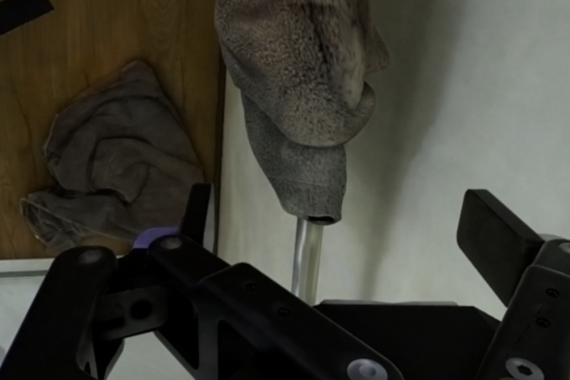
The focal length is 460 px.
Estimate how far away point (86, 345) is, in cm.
8.8
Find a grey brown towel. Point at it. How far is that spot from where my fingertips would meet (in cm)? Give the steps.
Where the fingertips would meet: pixel (331, 196), depth ≈ 17.3 cm
Grey brown towel: pixel (136, 149), depth ≈ 134.9 cm
Forward = object depth - fingertip depth = 134.9 - 17.3 = 117.6 cm
Right of the fingertips ≈ -37.8 cm
Down from the fingertips ≈ -6.5 cm
Total distance = √(forward² + right² + down²) = √(117.6² + (-37.8)² + (-6.5)²) = 123.7 cm
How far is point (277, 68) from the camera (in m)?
0.270
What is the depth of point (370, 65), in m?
0.258
